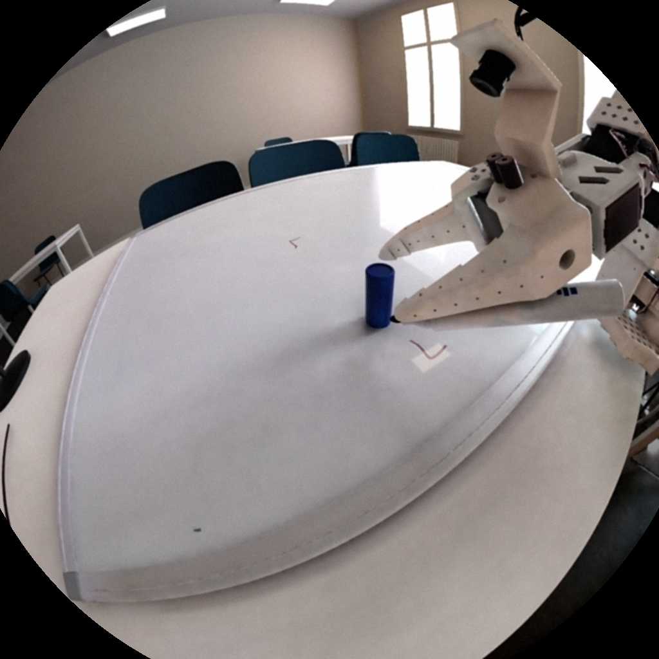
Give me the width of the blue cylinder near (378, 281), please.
16 millimeters
